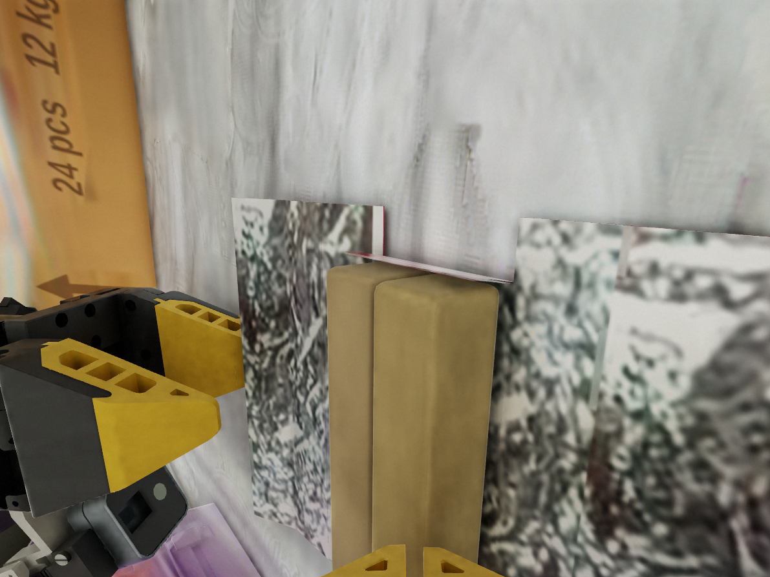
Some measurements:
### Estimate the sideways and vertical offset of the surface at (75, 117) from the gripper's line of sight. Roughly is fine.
0.23 m left and 0.13 m up to line up with the surface at (75, 117).

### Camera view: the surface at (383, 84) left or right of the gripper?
Should be left.

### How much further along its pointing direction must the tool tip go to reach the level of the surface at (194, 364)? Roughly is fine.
That'd be 0.12 m.

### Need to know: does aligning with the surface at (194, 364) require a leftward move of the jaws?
yep

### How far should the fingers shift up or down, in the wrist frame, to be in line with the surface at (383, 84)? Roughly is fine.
0.12 m up.

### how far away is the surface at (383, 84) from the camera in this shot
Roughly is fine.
0.15 m or so.

